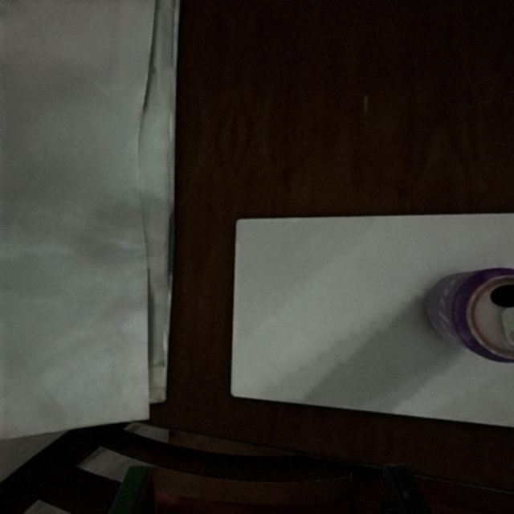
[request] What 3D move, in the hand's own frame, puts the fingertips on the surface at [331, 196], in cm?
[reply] Go 7.8 cm right, 8.4 cm up and 29.9 cm forward.
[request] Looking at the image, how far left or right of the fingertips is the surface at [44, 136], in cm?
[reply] Estimate: 22.2 cm left.
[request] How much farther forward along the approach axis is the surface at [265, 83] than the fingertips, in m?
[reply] About 0.357 m along the axis.
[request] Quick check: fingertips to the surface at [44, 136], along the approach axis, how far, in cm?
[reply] 28.1 cm from the fingertips.
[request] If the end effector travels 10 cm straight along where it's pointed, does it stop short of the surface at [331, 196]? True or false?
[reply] True
